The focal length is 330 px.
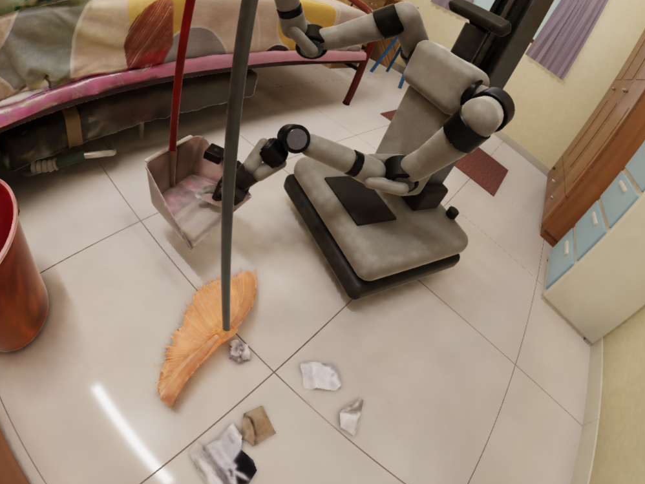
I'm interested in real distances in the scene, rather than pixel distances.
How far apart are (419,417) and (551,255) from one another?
1.248 metres

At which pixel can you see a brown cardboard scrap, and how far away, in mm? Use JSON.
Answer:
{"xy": [260, 422], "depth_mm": 660}

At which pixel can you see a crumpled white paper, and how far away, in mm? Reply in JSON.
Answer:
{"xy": [351, 413], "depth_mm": 726}

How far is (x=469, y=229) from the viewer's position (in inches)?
57.95

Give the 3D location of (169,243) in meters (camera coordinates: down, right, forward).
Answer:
(0.005, -0.443, 0.898)

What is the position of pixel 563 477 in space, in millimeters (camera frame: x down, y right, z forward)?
(801, 817, 717)

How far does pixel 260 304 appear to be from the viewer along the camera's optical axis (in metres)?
0.870

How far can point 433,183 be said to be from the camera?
100.5 cm

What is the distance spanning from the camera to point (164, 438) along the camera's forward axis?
0.564 meters

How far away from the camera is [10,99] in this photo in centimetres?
53.6

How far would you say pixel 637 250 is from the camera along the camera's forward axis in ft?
3.019

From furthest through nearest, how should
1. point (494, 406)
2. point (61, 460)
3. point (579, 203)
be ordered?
point (579, 203)
point (494, 406)
point (61, 460)

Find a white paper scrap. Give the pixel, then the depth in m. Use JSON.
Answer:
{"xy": [324, 371], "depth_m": 0.794}

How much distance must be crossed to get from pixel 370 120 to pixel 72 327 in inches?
72.52

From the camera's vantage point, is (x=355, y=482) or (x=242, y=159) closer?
(x=355, y=482)

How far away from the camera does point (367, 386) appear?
2.632 feet

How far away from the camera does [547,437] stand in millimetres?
818

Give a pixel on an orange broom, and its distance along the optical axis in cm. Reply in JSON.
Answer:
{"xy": [236, 300], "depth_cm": 82.4}

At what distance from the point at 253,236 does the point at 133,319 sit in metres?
0.445

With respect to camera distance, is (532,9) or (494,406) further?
(494,406)

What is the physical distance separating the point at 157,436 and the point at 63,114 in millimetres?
964
